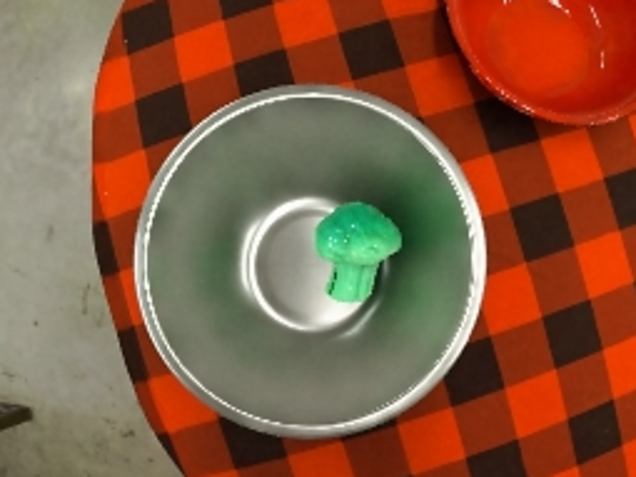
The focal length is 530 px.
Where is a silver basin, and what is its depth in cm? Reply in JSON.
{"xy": [298, 348], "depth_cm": 34.5}
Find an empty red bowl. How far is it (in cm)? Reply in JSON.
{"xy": [559, 48], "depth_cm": 37.0}
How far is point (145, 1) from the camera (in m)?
0.37
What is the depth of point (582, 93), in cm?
36.5
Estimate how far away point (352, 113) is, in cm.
29.5
